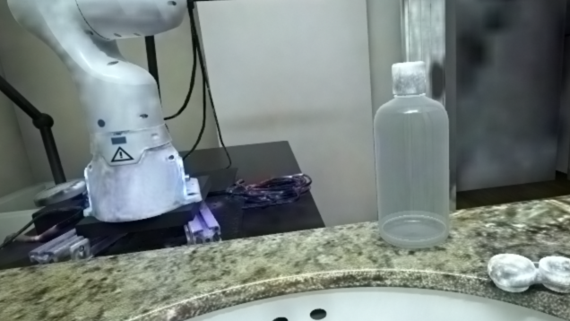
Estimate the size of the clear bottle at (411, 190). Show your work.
Real size ≈ 13.5 cm
Opposite edges: (411, 93), (412, 248)
Size in the image = √((412 − 411)² + (248 − 93)²) = 155 px
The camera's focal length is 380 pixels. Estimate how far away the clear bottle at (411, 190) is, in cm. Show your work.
Distance from the camera = focal length × real size / size in the image = 380 × 13.5 / 155 = 33.1 cm
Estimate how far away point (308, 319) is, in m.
0.318
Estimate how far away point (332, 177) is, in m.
2.047
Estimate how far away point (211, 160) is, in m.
1.373
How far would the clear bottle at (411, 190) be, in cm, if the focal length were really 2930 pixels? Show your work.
Distance from the camera = focal length × real size / size in the image = 2930 × 13.5 / 155 = 255.2 cm
